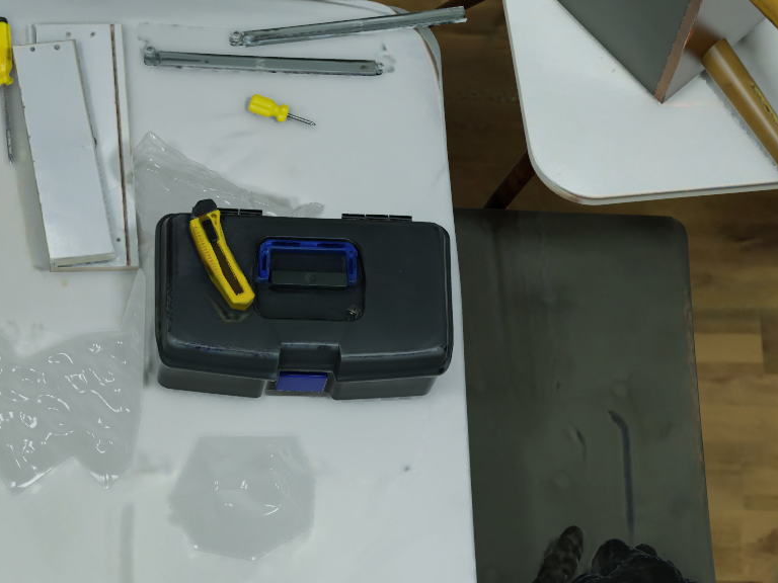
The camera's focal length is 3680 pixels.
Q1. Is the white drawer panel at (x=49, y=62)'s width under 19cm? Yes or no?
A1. yes

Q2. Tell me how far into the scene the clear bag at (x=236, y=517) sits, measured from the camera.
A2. 443cm

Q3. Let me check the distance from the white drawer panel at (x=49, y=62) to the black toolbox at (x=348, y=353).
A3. 57cm

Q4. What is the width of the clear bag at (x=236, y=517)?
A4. 18cm

